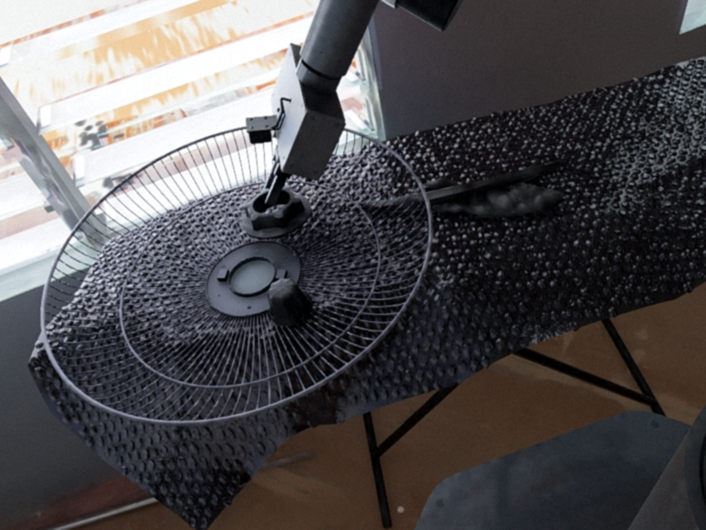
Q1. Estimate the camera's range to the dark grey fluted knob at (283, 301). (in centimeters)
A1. 57.9 cm

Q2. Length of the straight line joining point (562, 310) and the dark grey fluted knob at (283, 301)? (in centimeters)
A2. 29.9 cm

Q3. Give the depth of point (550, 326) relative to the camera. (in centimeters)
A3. 60.5 cm

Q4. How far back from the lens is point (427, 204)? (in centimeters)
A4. 59.3 cm

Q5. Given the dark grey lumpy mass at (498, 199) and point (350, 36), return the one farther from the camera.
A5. The dark grey lumpy mass at (498, 199)

